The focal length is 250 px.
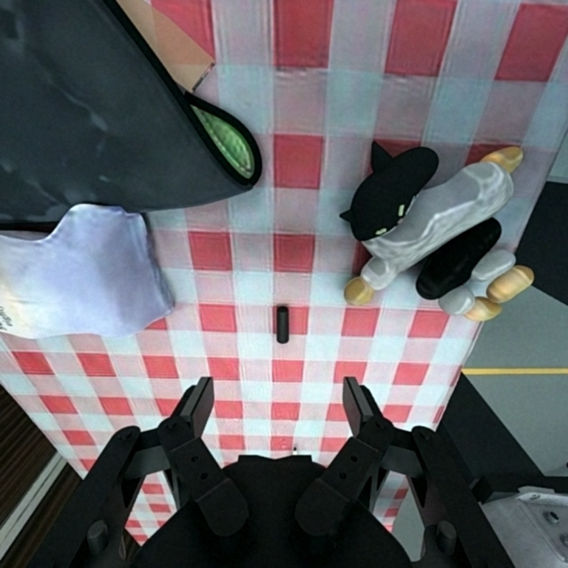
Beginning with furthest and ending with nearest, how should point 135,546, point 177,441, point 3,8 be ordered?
point 135,546
point 3,8
point 177,441

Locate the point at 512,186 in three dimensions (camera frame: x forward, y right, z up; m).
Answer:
(0.189, 0.170, 0.073)

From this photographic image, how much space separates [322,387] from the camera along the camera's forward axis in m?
0.346

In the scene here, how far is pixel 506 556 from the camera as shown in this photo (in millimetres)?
73

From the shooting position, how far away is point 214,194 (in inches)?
8.15

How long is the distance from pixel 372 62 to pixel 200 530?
0.898 feet

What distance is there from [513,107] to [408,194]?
0.114 metres

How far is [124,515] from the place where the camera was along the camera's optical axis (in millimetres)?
101

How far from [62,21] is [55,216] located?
5.32 inches

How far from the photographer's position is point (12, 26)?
0.165 meters

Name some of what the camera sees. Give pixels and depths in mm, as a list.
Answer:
- black cylinder [284,310]: 274 mm
- light purple package [89,261]: 205 mm

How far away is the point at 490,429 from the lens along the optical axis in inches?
21.94

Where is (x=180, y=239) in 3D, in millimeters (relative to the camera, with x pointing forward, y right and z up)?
(246, -101, 43)

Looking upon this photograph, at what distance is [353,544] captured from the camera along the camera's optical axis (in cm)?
7.6

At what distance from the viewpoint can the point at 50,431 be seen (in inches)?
15.46

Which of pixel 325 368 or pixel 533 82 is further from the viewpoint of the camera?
pixel 325 368

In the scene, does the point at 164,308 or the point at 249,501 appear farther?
the point at 164,308

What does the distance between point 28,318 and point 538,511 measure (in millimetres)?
776
